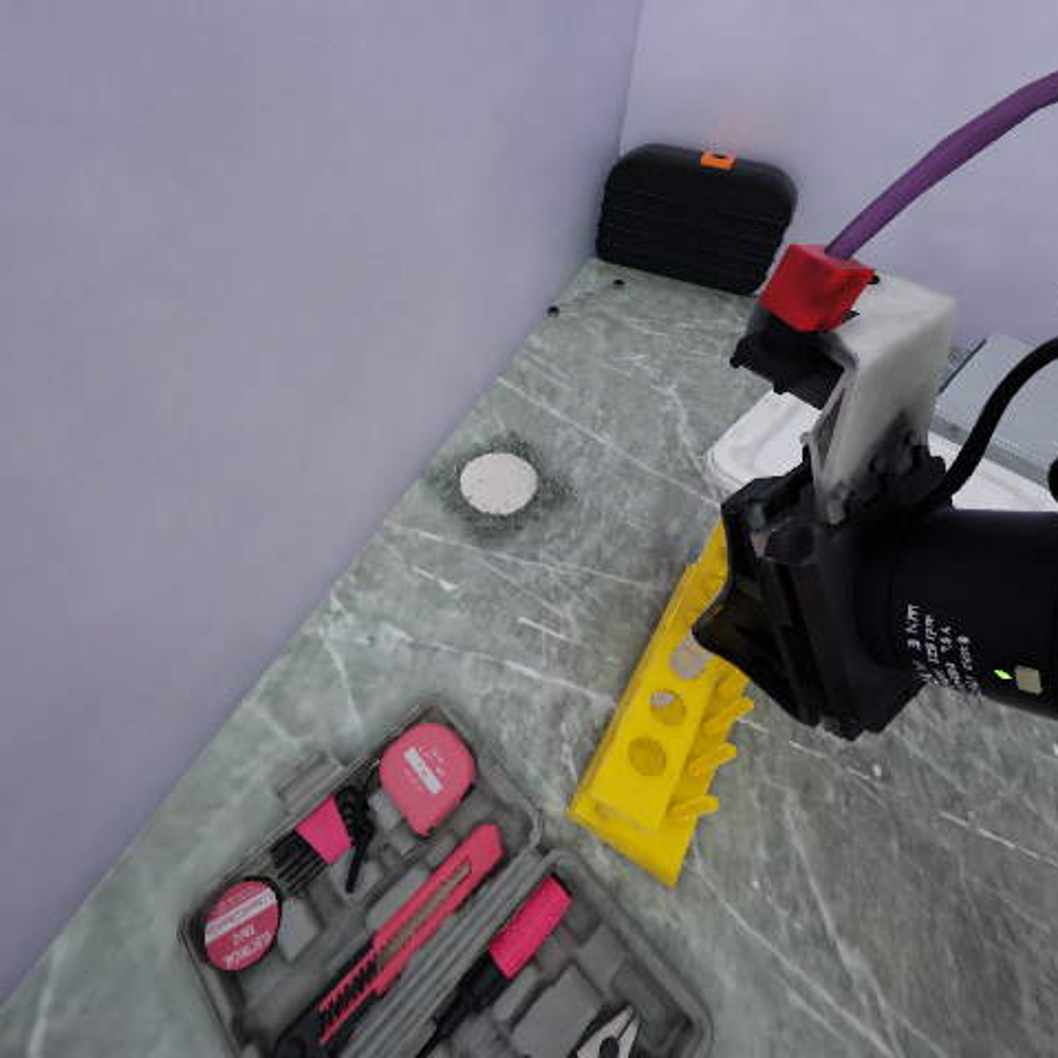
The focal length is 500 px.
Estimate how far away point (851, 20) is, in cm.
53.0
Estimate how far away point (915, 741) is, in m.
0.38
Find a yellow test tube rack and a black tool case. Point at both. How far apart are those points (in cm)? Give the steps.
Yellow test tube rack: at (642, 763), depth ~ 35.4 cm
Black tool case: at (644, 195), depth ~ 67.0 cm
Gap in the image plane ~ 61.9 cm
Depth gap = 67.0 - 35.4 = 31.6 cm
Total distance = sqrt(gap in the image plane**2 + depth gap**2) = sqrt(61.9**2 + 31.6**2) = 69.5 cm
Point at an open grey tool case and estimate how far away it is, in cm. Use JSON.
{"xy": [245, 1023], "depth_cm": 28.0}
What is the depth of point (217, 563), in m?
0.31
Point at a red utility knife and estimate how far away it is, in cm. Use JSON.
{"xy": [389, 962], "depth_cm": 28.8}
